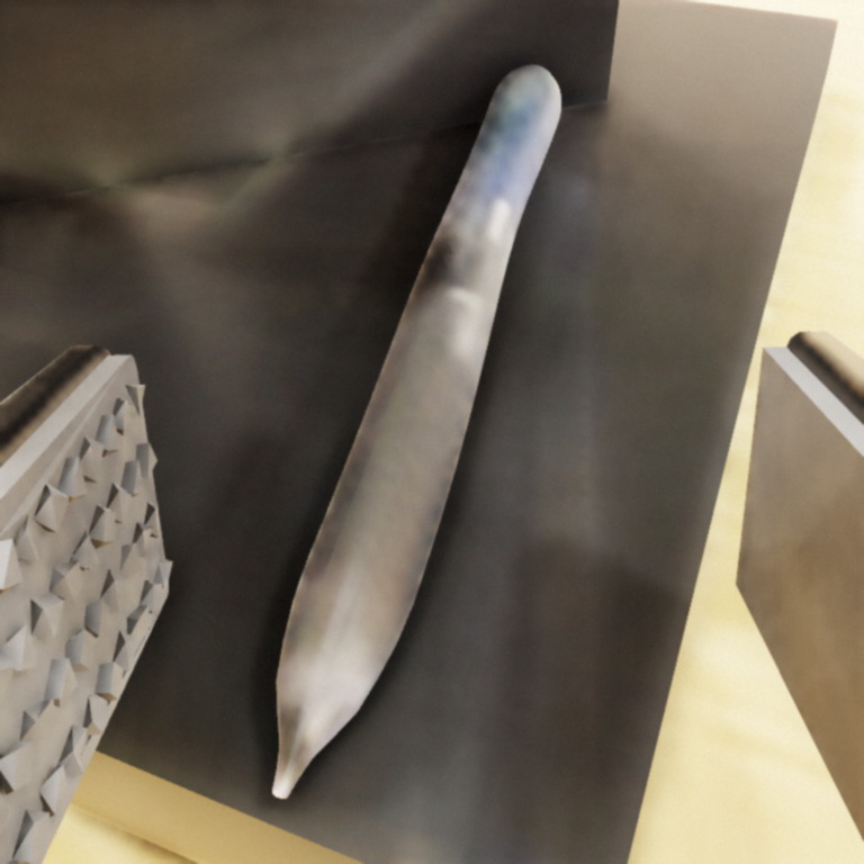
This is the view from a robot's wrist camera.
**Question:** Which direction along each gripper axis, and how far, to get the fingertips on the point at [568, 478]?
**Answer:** 1.5 centimeters right, 1.3 centimeters down, 2.5 centimeters forward

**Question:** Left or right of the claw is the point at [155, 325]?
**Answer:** left

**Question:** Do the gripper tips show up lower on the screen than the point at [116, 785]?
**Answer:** no

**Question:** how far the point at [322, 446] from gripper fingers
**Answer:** 3.6 centimeters

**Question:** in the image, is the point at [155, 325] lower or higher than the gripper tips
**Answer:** higher

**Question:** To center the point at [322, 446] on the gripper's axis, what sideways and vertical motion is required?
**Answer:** 1.6 centimeters left, 1.1 centimeters down

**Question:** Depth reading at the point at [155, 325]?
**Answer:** 14.3 centimeters

